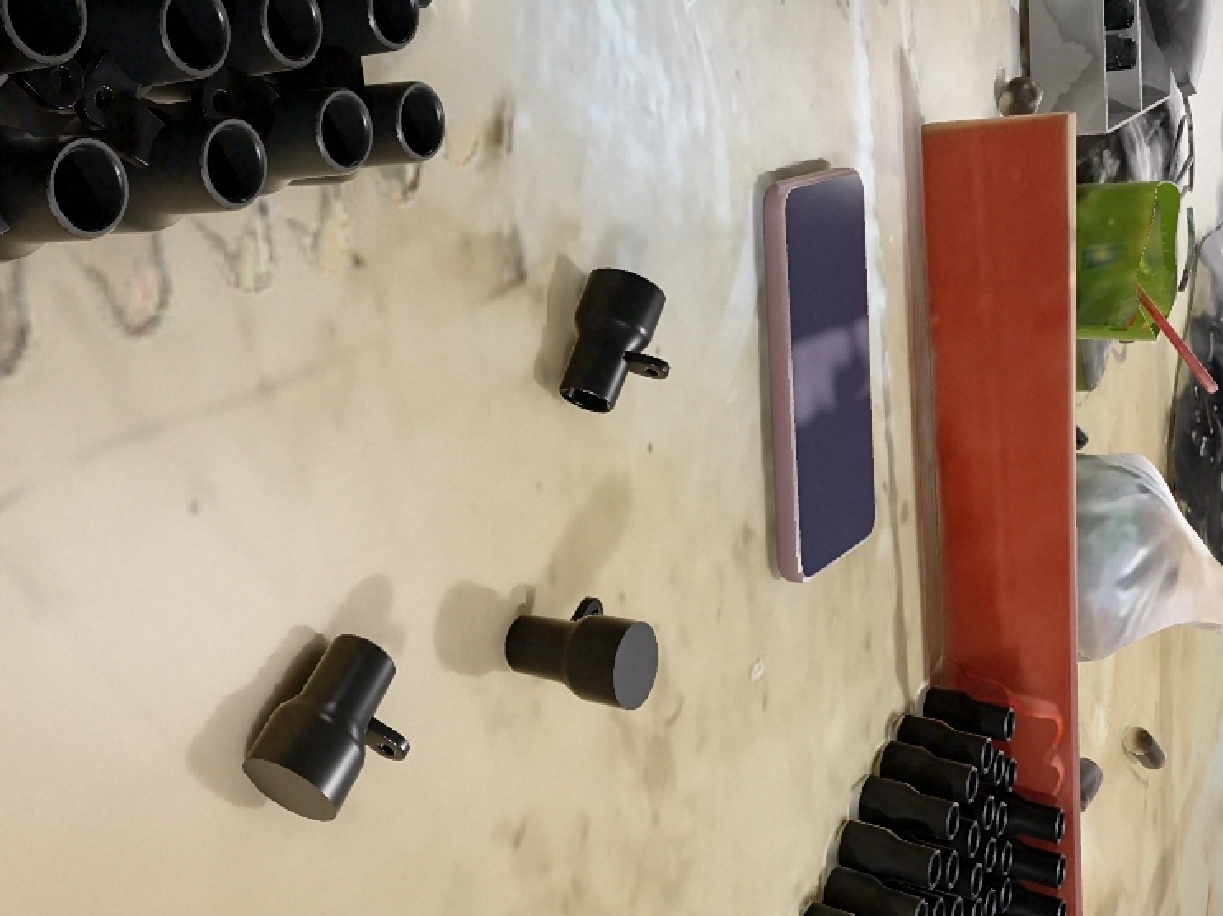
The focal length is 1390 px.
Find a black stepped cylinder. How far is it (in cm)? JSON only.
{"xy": [9, 183], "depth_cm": 24.6}
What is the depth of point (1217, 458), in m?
1.25
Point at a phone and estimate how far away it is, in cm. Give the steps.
Pixel: (831, 518)
Edges: (812, 173), (826, 567)
Apparent span = sqrt((826 - 812)^2 + (567 - 173)^2) = 394 px
Physical span ≈ 16.7 cm
Distance from the camera = focal length * physical span / apparent span = 1390 * 16.7 / 394 = 58.9 cm
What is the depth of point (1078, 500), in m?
0.77
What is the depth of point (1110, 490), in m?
0.76
